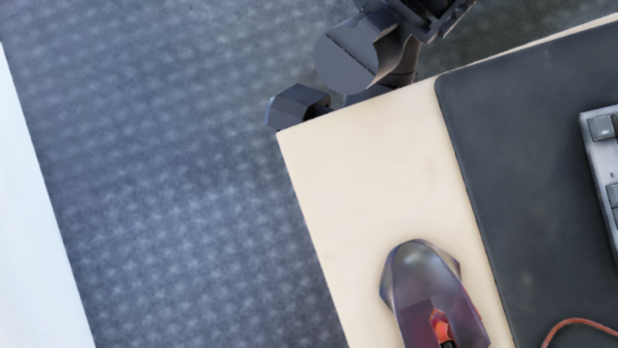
1. i need the depth for point 47,75
I need it in cm. Just the number.
201
2. Which is at less depth: point 90,246 or point 341,173?
point 341,173
3. Along the viewing direction, how far away is point 193,41? I need it in cm. Just the number.
201
4. What's the z-distance of point 457,191 from the camera? I need it in cm. Just the number.
120
5. Depth reading at point 5,20? I need it in cm. Just the number.
203
6. Give me the range from the camera to point 14,14. I need it in cm. Just the number.
203
